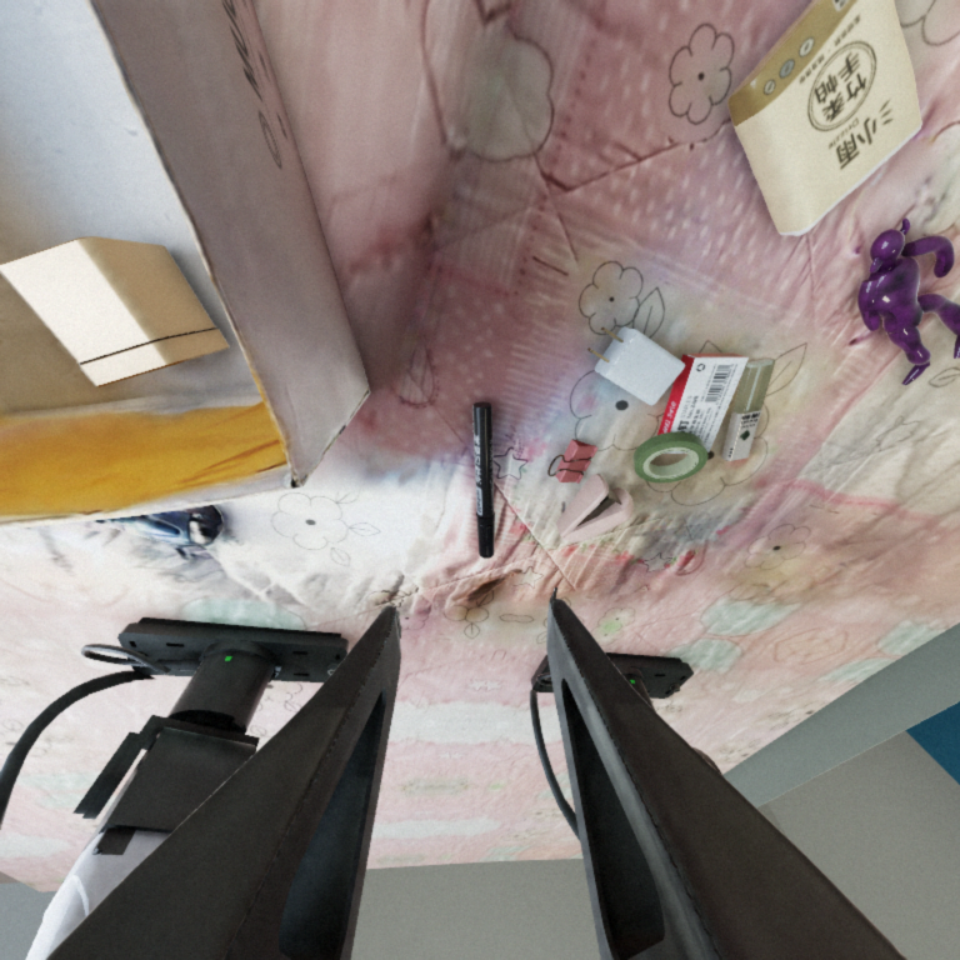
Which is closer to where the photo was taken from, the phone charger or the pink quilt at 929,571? The phone charger
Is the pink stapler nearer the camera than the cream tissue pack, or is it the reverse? The cream tissue pack
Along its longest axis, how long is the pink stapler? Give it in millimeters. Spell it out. Fifty-seven millimetres
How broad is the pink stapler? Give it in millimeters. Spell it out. Thirty-eight millimetres
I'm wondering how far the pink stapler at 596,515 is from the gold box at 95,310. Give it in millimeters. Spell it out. Three hundred five millimetres
